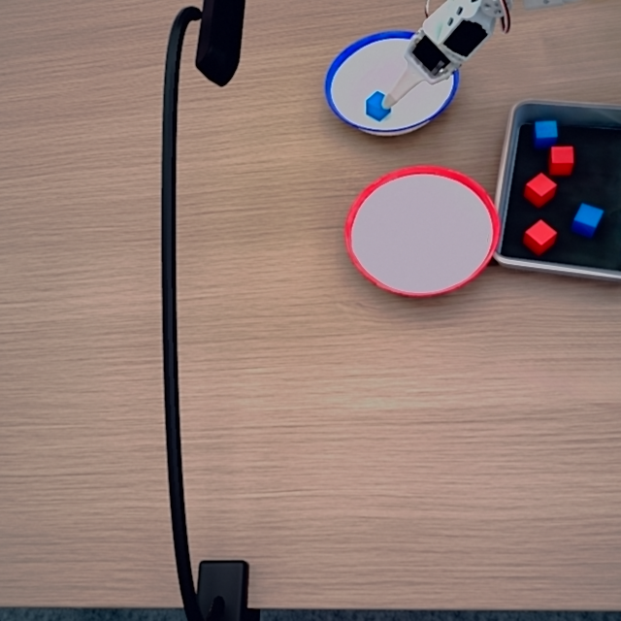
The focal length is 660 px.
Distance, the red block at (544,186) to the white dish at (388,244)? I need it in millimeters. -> roughly 155 mm
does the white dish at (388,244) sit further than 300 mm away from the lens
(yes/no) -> yes
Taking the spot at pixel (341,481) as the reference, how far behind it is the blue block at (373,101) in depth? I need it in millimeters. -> roughly 138 mm
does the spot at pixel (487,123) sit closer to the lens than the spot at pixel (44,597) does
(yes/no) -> no
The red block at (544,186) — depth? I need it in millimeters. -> roughly 617 mm
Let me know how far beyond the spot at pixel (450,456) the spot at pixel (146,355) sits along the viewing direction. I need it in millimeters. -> roughly 90 mm
